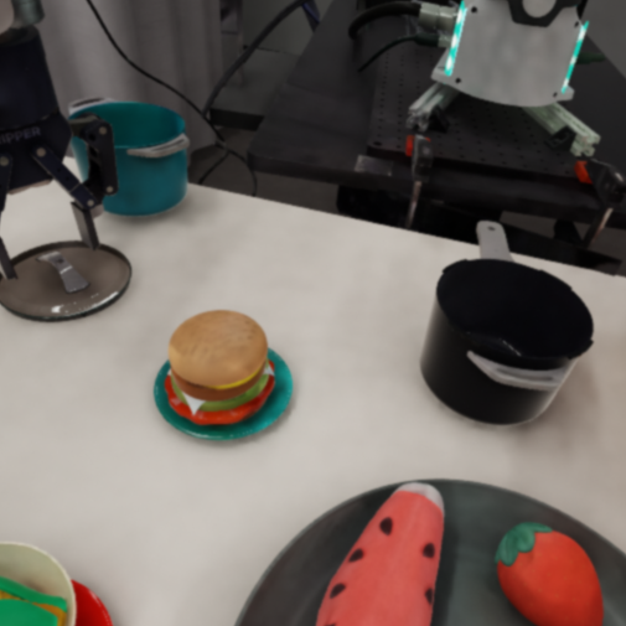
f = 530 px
Question: In terms of depth, which comes first from the camera: the red strawberry at pixel 528,574 or the toy hamburger at pixel 231,378?
(1) the toy hamburger (2) the red strawberry
Answer: (2) the red strawberry

Question: What's the z-distance of the spot at 248,372 from the camera?
(1) 34.9 centimetres (2) 54.0 centimetres
Answer: (1) 34.9 centimetres

Question: Find the real distance, not the image one, between the black pot at pixel 481,336 and the red strawberry at pixel 528,574.
(1) 13.9 centimetres (2) 40.3 centimetres (3) 68.7 centimetres (4) 23.6 centimetres
Answer: (4) 23.6 centimetres

Question: Estimate how far from the lens the red watermelon slice at pixel 361,622 is.
(1) 45.2 centimetres (2) 23.1 centimetres
Answer: (2) 23.1 centimetres

Question: Compute the depth of the black pot at pixel 481,336 in camera coordinates.
(1) 231.3 centimetres (2) 46.7 centimetres (3) 135.7 centimetres (4) 79.6 centimetres
Answer: (2) 46.7 centimetres

